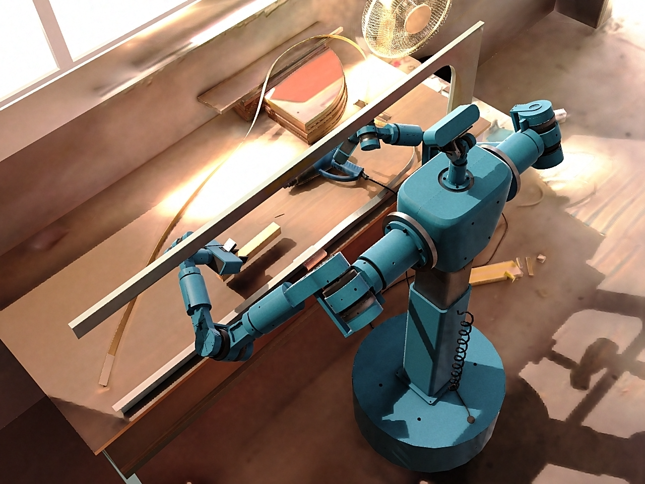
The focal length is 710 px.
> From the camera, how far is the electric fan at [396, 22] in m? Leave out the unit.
2.90
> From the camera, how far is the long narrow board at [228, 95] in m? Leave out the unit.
2.62
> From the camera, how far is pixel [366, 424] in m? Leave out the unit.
2.57
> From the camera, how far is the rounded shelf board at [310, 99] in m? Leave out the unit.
2.62
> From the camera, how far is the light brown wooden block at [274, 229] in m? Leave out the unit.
2.29
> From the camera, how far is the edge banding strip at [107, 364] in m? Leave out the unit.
2.08
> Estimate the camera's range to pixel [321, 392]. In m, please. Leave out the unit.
2.89
